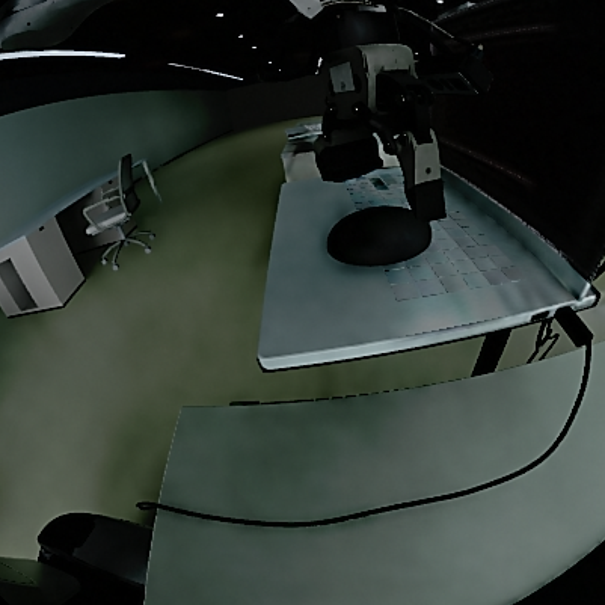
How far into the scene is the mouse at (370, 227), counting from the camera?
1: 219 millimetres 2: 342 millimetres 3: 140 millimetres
1
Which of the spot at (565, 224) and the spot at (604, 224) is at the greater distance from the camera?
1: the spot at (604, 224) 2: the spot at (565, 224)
2
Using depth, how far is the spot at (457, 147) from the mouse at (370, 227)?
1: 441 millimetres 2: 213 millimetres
2
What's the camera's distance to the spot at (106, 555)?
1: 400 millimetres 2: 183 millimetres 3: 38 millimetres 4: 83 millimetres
1
